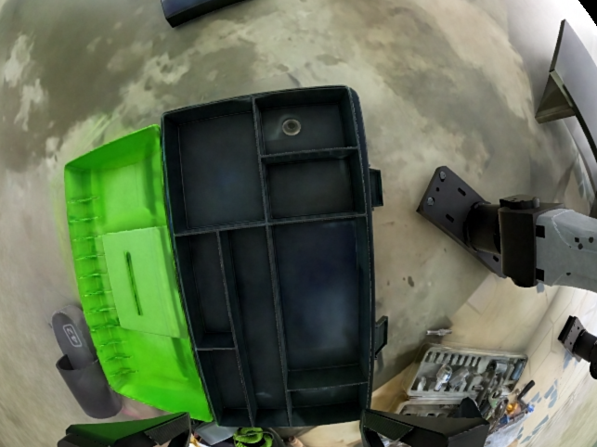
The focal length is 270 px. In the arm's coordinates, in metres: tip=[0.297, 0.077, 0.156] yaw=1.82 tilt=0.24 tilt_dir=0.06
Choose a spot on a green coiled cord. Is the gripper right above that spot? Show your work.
Green coiled cord: at (242, 436)
Spot straight below the gripper: (280, 320)
Error right in the picture: about -0.060 m
Error up in the picture: about -0.264 m
Picture right, in the arm's axes = (cos(yaw), sin(yaw)) = (cos(1.82), sin(1.82)) = (-0.247, 0.969)
Picture up, in the arm's axes = (-sin(yaw), cos(yaw)) = (-0.969, -0.247)
Move = error right * picture right + error up * picture up = -0.060 * (-0.247, 0.969) + (-0.264) * (-0.969, -0.247) = (0.271, 0.007) m
Goal = tip + move = (0.297, 0.077) + (0.271, 0.007) = (0.568, 0.084) m
Length of the move = sqrt(0.271^2 + 0.007^2) = 0.271 m
Lined up (within 0.02 m)? 0.271 >= 0.02, so no
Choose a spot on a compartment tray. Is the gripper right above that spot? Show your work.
Compartment tray: at (274, 327)
Spot straight below the gripper: (280, 320)
Error right in the picture: about -0.007 m
Error up in the picture: about -0.014 m
Picture right, in the arm's axes = (cos(yaw), sin(yaw)) = (cos(1.82), sin(1.82)) = (-0.247, 0.969)
Picture up, in the arm's axes = (-sin(yaw), cos(yaw)) = (-0.969, -0.247)
Move = error right * picture right + error up * picture up = -0.007 * (-0.247, 0.969) + (-0.014) * (-0.969, -0.247) = (0.015, -0.003) m
Goal = tip + move = (0.297, 0.077) + (0.015, -0.003) = (0.312, 0.074) m
Length of the move = sqrt(0.015^2 + (-0.003)^2) = 0.015 m
Lined up (within 0.02 m)? 0.015 < 0.02, so yes
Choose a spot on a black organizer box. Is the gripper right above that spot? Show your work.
Black organizer box: at (159, 346)
Spot straight below the gripper: (280, 320)
Error right in the picture: about -0.183 m
Error up in the picture: about -0.088 m
Picture right, in the arm's axes = (cos(yaw), sin(yaw)) = (cos(1.82), sin(1.82)) = (-0.247, 0.969)
Picture up, in the arm's axes = (-sin(yaw), cos(yaw)) = (-0.969, -0.247)
Move = error right * picture right + error up * picture up = -0.183 * (-0.247, 0.969) + (-0.088) * (-0.969, -0.247) = (0.130, -0.156) m
Goal = tip + move = (0.297, 0.077) + (0.130, -0.156) = (0.427, -0.079) m
Length of the move = sqrt(0.130^2 + (-0.156)^2) = 0.203 m
Lined up (within 0.02 m)? 0.203 >= 0.02, so no
